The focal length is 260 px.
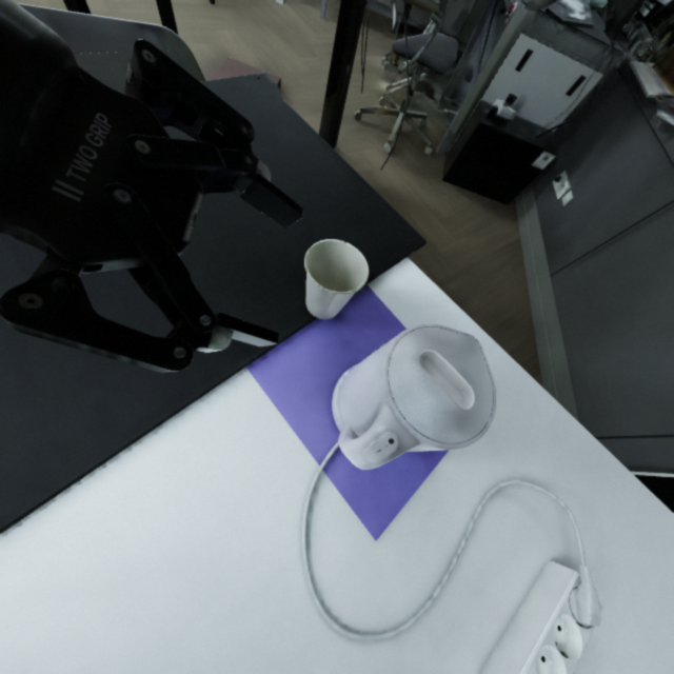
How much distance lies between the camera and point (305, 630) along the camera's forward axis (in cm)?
29.3

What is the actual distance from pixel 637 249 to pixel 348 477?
165.2 cm

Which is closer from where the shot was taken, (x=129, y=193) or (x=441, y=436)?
(x=129, y=193)

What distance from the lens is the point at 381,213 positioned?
0.565m

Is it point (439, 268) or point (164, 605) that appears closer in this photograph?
point (164, 605)

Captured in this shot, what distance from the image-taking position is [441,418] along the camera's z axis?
22.8cm

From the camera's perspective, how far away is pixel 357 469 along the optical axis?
369 millimetres

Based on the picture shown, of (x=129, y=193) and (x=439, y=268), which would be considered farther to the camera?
(x=439, y=268)

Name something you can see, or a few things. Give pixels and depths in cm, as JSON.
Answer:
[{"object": "white power strip", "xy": [540, 637], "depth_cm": 31.0}, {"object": "white electric kettle", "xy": [408, 393], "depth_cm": 23.1}, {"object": "white power cord", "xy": [304, 550], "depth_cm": 31.5}, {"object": "chair", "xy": [436, 17], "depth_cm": 130.1}, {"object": "white paper cup", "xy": [338, 270], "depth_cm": 41.1}]

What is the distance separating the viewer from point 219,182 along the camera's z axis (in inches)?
6.03

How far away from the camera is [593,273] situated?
1.319 metres

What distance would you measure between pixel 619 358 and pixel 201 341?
161.5 centimetres

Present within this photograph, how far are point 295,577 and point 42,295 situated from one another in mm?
374

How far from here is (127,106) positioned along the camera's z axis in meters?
0.115

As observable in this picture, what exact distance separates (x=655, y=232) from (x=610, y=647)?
1.516 m

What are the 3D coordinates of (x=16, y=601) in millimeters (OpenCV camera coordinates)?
(-310, 256, 253)

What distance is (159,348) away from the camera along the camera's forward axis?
4.38 inches

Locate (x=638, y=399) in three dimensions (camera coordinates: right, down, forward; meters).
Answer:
(1.180, 0.245, 1.021)
